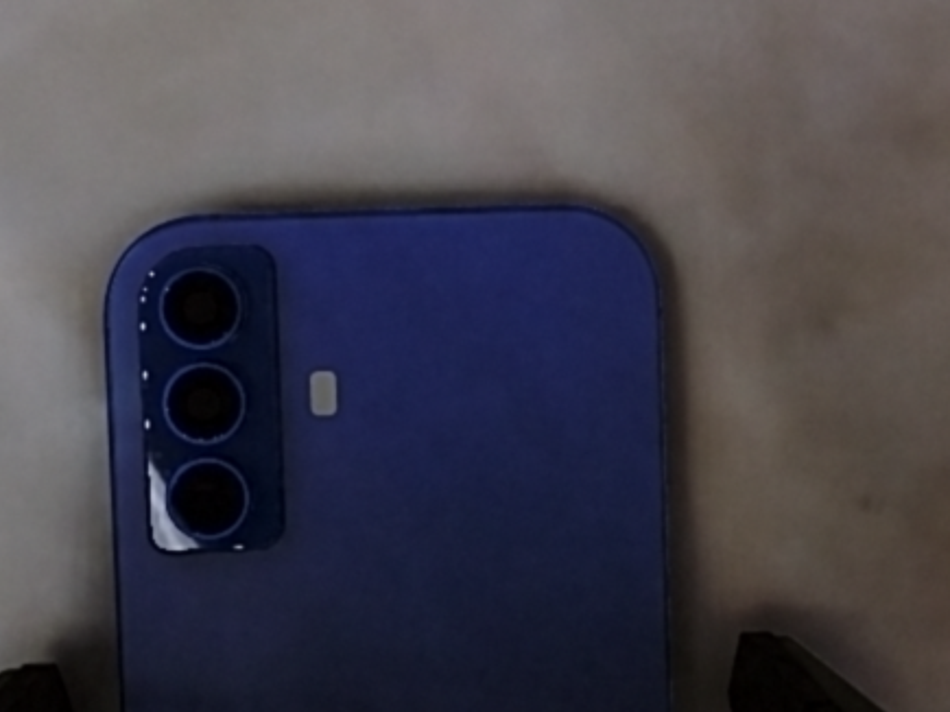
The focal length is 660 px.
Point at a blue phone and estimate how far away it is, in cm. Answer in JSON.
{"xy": [407, 603], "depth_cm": 8.4}
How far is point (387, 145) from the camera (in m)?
0.091
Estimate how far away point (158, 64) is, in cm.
9.0
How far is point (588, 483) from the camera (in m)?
0.084
